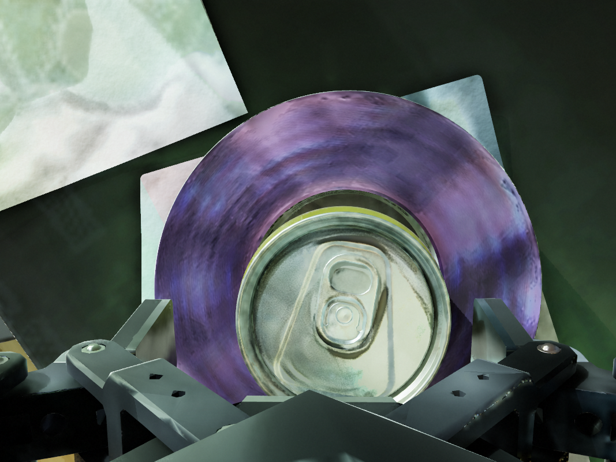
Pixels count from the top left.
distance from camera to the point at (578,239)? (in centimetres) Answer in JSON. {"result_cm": 31.1}
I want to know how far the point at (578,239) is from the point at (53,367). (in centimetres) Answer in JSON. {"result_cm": 24.3}
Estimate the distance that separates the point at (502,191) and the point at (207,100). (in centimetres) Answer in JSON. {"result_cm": 13.9}
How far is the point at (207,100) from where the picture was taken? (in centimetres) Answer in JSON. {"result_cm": 31.1}
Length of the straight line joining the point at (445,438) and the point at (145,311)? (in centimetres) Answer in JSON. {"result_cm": 10.1}
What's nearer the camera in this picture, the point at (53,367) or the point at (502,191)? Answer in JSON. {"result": "point at (53,367)"}
